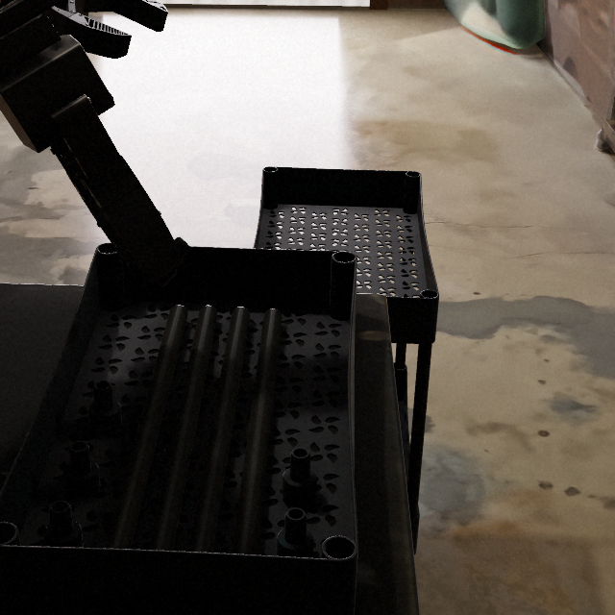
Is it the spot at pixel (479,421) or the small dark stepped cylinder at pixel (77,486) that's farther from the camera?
The spot at pixel (479,421), it's more distant.
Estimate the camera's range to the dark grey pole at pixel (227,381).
It's roughly 2.5 ft from the lens.
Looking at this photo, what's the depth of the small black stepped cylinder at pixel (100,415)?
2.3 ft or so.
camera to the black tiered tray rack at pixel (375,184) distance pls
About 4.5 ft from the camera.
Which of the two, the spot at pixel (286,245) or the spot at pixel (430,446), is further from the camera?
the spot at pixel (430,446)
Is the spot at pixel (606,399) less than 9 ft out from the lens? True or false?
True
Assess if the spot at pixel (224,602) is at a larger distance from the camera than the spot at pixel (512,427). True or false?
False
